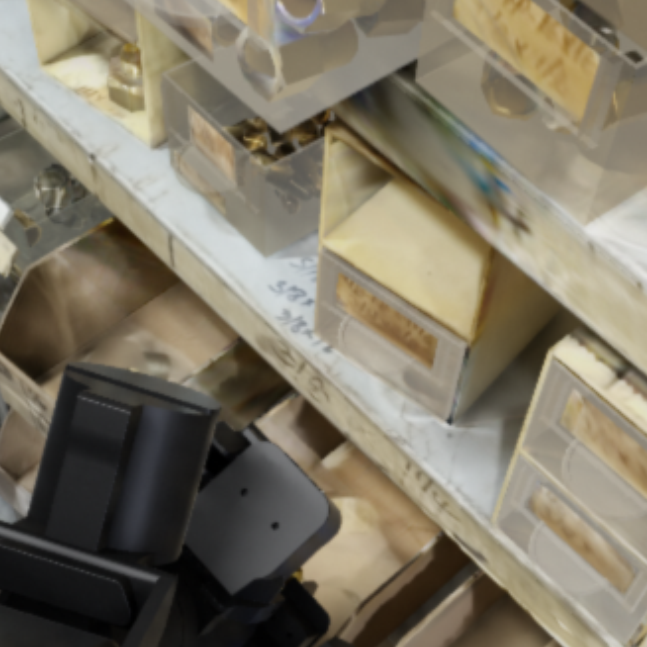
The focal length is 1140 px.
**distance camera point <161, 70>
Use inches. Answer in JSON.**
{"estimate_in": 25.3}

**Please compute the straight-line distance between point <161, 70> and point <258, 491>. Use inches. Answer in JSON.**
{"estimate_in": 10.3}

**Distance between point <549, 305> and point <88, 501> please
Use inches. Answer in JSON.**
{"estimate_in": 11.3}

**Distance of point <586, 376> relative to point <46, 305>? Use inches. Answer in JSON.**
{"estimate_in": 18.4}

**If I'm looking through this camera, how far away is point <586, 376>? Use inches. Answer in JSON.**
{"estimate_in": 16.5}

**I want to know how far point <549, 305> is from the camera. Use inches. Answer in JSON.**
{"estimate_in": 23.4}

**Is point <46, 305> less than 22 inches from the camera? Answer in JSON.**
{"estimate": false}

**Looking at this photo, what's the depth of point <258, 491>? Use inches. Answer in JSON.**
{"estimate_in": 19.2}

